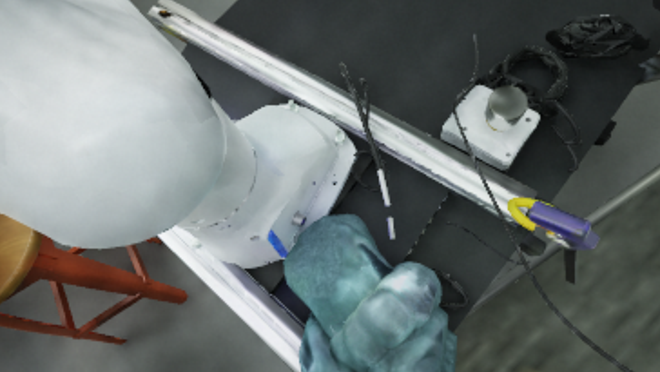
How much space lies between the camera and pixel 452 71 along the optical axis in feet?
1.970

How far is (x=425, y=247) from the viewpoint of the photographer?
532mm

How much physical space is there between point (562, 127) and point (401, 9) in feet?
0.931

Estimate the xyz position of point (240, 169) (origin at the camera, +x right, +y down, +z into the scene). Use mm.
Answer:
(-78, -15, 390)

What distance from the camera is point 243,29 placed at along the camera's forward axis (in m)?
0.690

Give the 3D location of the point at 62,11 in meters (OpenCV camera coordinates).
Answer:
(-0.114, -0.074, 0.187)

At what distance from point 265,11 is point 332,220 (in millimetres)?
387

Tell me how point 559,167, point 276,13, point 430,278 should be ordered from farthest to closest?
point 276,13 → point 559,167 → point 430,278

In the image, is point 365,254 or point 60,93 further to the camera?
point 365,254

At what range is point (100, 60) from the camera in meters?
0.186

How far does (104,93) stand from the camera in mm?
181

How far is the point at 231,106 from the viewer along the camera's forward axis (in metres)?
0.632

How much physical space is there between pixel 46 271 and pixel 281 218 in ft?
2.481

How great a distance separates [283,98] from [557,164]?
36.4cm

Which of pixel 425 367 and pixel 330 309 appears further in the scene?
pixel 330 309

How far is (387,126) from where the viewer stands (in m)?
0.550

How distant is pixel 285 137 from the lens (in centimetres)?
48.9
